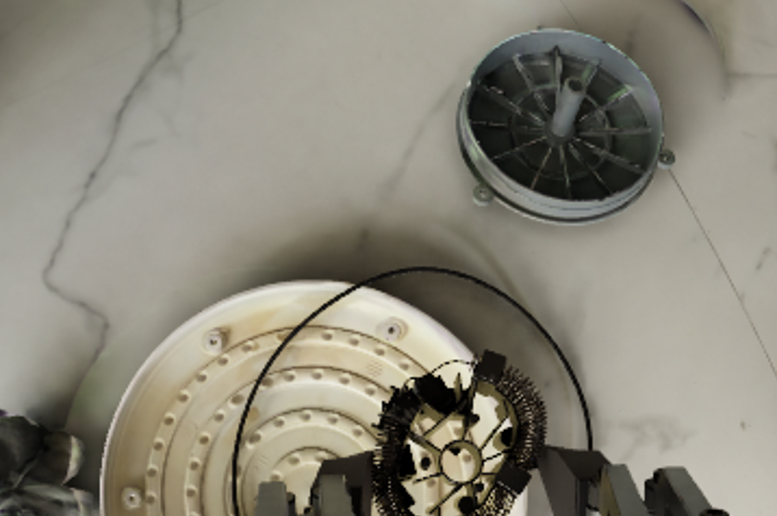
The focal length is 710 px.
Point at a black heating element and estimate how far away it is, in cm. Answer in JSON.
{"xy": [389, 478], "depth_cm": 21.2}
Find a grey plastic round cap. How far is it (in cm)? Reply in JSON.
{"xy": [545, 135], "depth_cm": 36.6}
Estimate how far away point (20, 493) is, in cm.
30.6
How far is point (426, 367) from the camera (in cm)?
33.6
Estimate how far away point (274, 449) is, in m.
0.335
